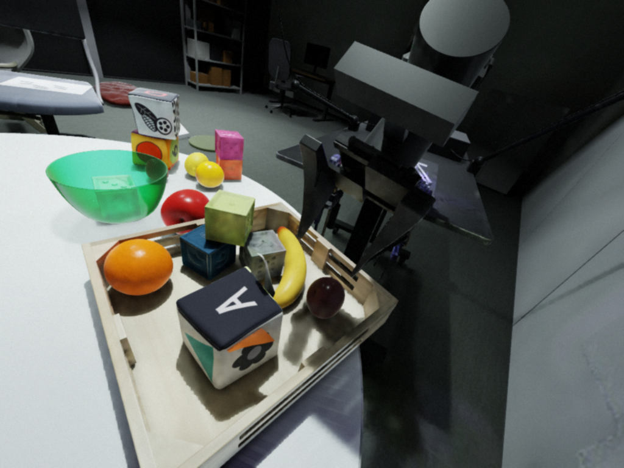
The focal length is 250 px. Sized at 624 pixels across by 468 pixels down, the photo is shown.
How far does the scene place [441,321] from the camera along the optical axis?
140.1 centimetres

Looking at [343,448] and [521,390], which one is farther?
[521,390]

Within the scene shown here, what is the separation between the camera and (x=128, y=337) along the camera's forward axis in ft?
0.895

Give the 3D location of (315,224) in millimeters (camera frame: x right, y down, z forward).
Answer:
(12, -28, 734)

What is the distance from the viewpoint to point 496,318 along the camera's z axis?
152.2 cm

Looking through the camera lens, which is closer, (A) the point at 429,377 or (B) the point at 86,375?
(B) the point at 86,375

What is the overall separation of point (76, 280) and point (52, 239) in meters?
0.103

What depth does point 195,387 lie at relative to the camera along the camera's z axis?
0.248m

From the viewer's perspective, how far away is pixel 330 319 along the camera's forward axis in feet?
1.149

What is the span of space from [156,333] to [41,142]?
0.626m

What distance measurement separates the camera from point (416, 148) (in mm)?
230

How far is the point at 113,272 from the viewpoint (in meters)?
0.274

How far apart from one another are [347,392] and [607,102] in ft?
3.437

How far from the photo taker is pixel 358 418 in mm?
263

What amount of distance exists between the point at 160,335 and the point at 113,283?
0.260 feet

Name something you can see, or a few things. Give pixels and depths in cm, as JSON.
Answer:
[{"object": "dark brown toy fruit", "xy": [322, 295], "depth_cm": 31.9}, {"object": "blue block", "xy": [214, 256], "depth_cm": 34.8}, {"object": "green cube", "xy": [222, 208], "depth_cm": 32.6}, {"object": "green bowl", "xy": [116, 163], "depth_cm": 45.4}]

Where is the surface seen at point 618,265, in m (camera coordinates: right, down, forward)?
(1.206, 0.126, 0.974)

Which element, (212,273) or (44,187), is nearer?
(212,273)
